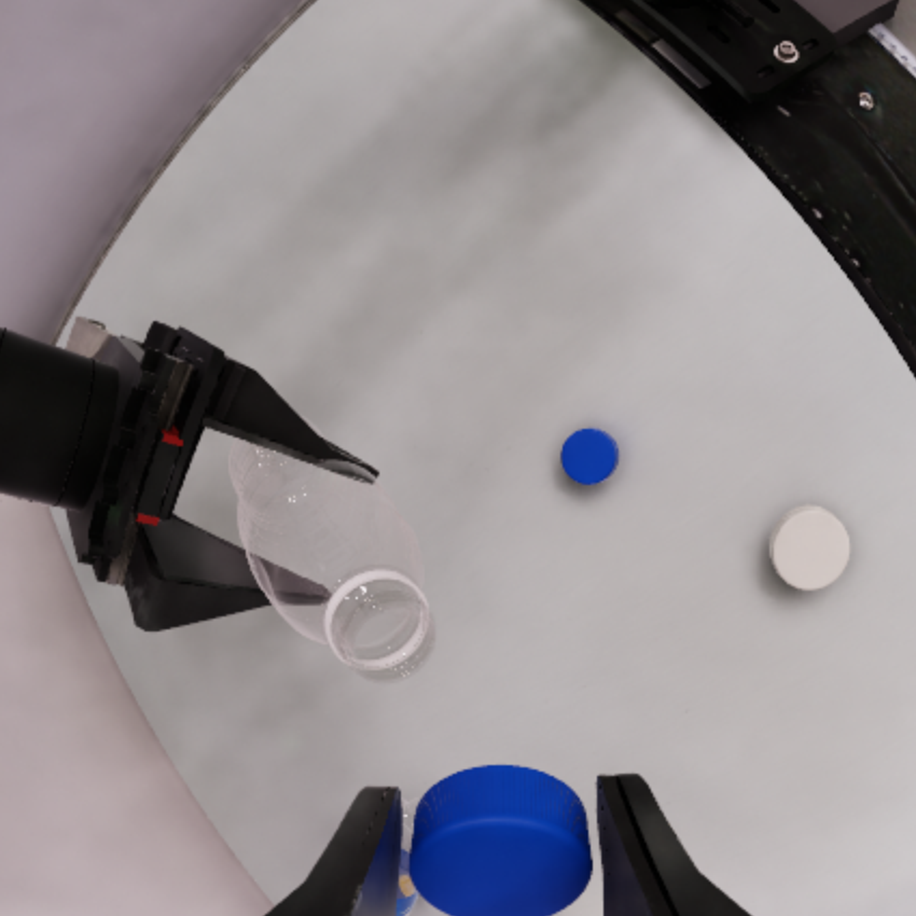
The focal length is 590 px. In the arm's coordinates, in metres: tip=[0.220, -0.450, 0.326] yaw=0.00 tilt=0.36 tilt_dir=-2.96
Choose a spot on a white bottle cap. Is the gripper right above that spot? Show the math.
White bottle cap: pixel (809, 554)
Where the gripper would land: (655, 558)
Offset right in the image ≈ 0.083 m
Offset up in the image ≈ 0.010 m
Image right, in the arm's axes = (cos(yaw), sin(yaw)) = (cos(0.00), sin(0.00)) = (1.000, 0.000)
Image up, in the arm's axes = (-sin(yaw), cos(yaw)) = (0.000, 1.000)
Move = offset right × image right + offset up × image up = 0.083 × (1.000, 0.000) + 0.010 × (0.000, 1.000) = (0.083, 0.010) m
New position = tip + move = (0.220, -0.450) + (0.083, 0.010) = (0.303, -0.440) m
Distance to move = √(0.083² + 0.010²) = 0.084 m
Lined up (within 0.02 m)? 0.084 ≥ 0.02, so no
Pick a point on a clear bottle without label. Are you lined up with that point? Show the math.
Clear bottle without label: pixel (328, 567)
Where the gripper would land: (655, 558)
Offset right in the image ≈ -0.075 m
Offset up in the image ≈ 0.034 m
Image right, in the arm's axes = (cos(yaw), sin(yaw)) = (cos(0.00), sin(0.00)) = (1.000, 0.000)
Image up, in the arm's axes = (-sin(yaw), cos(yaw)) = (0.000, 1.000)
Move = offset right × image right + offset up × image up = -0.075 × (1.000, 0.000) + 0.034 × (0.000, 1.000) = (-0.075, 0.034) m
New position = tip + move = (0.220, -0.450) + (-0.075, 0.034) = (0.145, -0.416) m
Distance to move = √((-0.075)² + 0.034²) = 0.082 m
Lined up (within 0.02 m)? 0.082 ≥ 0.02, so no
